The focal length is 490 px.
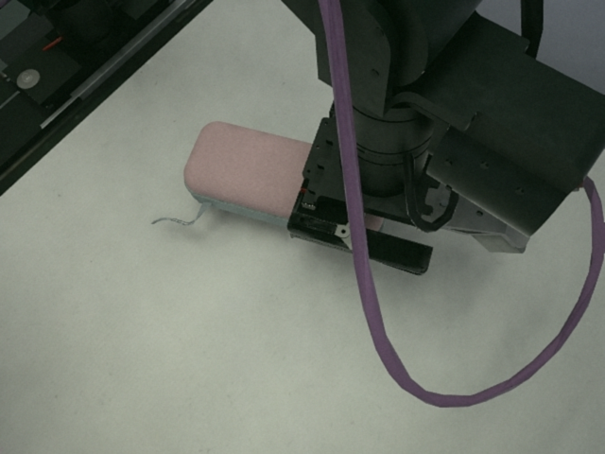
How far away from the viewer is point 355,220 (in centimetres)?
17.7

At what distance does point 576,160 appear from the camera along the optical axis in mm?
188

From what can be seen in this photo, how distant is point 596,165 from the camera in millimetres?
460

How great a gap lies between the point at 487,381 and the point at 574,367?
7.2cm

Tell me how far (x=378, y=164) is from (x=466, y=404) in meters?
0.135

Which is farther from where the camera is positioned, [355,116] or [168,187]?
[168,187]

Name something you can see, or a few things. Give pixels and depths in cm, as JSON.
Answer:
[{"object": "pink case", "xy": [225, 167], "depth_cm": 40.3}]

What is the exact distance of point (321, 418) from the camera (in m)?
0.404

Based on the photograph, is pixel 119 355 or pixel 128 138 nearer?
pixel 119 355

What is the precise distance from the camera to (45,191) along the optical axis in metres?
0.500

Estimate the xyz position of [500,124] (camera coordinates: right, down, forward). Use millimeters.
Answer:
(80, -41, 196)

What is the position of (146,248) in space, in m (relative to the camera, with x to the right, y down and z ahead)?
(-0.151, 0.021, 0.469)

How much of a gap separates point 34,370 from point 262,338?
208 mm

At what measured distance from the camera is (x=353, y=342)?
42.3cm

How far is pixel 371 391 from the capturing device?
16.06 inches

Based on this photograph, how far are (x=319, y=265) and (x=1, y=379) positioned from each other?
30.4 centimetres

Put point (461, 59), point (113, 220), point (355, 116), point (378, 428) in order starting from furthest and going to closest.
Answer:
1. point (113, 220)
2. point (378, 428)
3. point (355, 116)
4. point (461, 59)

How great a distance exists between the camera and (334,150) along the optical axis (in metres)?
0.337
